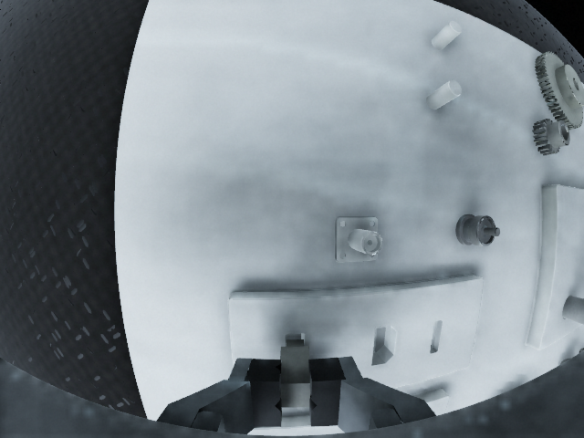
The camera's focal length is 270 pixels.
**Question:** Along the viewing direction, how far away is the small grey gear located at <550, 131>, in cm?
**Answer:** Around 10.5 cm.

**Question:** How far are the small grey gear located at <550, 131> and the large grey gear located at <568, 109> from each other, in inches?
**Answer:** roughly 2.2 in

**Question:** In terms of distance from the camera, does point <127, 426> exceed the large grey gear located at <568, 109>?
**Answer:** no

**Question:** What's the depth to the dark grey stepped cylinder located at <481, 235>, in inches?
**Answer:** Its depth is about 3.9 in.

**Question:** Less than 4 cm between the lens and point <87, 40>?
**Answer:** no

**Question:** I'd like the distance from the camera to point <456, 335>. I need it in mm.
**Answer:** The depth is 105 mm.

